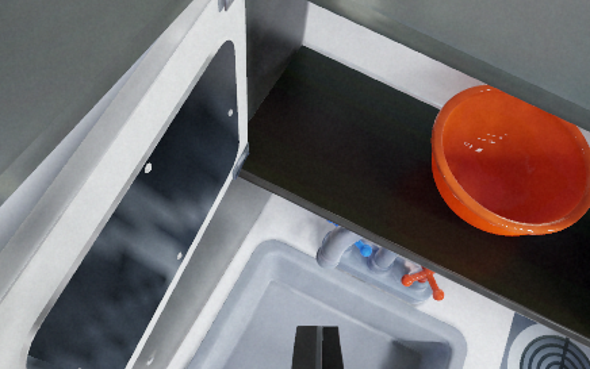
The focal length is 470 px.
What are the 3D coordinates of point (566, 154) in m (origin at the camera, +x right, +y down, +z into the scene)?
(0.184, -0.020, 0.305)

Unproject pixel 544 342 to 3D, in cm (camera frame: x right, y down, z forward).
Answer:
(27.8, 17.6, 49.1)

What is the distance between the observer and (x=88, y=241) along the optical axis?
16.0cm

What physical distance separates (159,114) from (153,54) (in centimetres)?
2.1

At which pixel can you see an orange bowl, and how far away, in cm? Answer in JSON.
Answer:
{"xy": [531, 184], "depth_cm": 32.3}

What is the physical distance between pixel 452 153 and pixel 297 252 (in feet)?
0.77

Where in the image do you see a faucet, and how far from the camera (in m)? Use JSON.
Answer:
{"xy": [338, 241], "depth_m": 0.365}

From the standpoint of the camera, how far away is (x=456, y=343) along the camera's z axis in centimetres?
47.9

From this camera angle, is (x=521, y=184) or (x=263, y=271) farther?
(x=263, y=271)

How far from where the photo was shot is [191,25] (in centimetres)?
17.8

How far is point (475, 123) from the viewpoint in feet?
1.08

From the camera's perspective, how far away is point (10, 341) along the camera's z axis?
0.14 m

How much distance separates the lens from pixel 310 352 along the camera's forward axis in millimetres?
105

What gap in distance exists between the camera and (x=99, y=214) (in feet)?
0.53

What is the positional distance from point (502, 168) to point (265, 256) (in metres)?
0.27

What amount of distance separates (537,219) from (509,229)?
53 mm

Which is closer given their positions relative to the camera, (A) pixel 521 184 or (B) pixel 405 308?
(A) pixel 521 184

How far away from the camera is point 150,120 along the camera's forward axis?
173mm

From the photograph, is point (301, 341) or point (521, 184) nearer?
point (301, 341)
